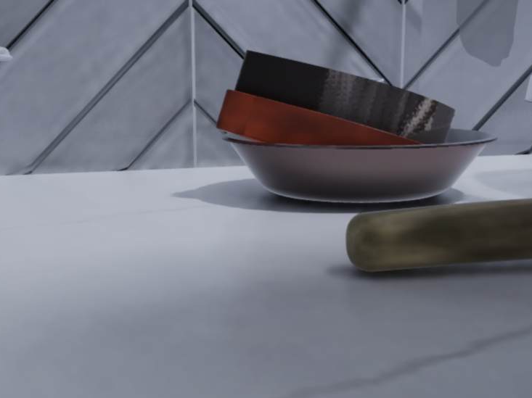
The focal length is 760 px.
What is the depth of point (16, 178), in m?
0.466
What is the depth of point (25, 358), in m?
0.154
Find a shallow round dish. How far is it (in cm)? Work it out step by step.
Position in the image: (409, 165)
Endpoints: (248, 168), (470, 164)
Size in pixels = sqrt((470 - 248)^2 + (168 - 164)^2) = 222 px
Actual size ≈ 10.0 cm
Depth = focal length * actual size / size in pixels = 760 * 10.0 / 222 = 34.2 cm
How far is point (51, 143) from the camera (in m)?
0.487
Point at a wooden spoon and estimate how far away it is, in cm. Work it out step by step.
Position in the image: (525, 238)
Endpoints: (453, 203), (458, 264)
Size in pixels = sqrt((458 - 453)^2 + (264 - 203)^2) = 61 px
Actual size ≈ 1.7 cm
Depth = focal length * actual size / size in pixels = 760 * 1.7 / 61 = 21.2 cm
